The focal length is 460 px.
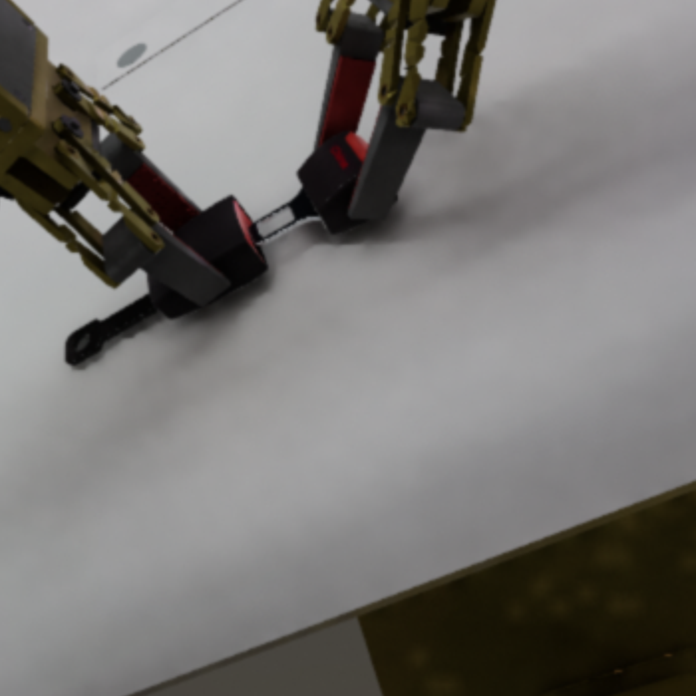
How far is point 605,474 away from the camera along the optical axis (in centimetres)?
18.5

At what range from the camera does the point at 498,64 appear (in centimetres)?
33.2

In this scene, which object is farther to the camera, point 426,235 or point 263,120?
point 263,120

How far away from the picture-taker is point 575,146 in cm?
27.6

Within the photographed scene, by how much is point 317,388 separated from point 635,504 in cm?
14.2

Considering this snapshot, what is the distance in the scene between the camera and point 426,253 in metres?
0.267

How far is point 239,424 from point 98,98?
186 mm

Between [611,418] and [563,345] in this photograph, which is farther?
[563,345]

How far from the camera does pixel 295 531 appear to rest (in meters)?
0.204

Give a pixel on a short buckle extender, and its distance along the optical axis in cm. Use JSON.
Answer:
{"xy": [337, 183], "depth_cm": 27.1}

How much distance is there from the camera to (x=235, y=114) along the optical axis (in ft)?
1.331

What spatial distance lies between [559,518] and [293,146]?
302 millimetres

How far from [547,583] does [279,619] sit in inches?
19.10

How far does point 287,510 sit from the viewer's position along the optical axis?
0.210 meters

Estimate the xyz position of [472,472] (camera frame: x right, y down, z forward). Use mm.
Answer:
(51, 54, 198)

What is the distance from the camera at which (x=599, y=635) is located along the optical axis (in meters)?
0.517

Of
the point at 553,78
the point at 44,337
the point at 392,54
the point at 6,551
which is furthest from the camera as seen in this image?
the point at 44,337

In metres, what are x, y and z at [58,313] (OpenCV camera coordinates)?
(-0.225, -0.026, 0.342)
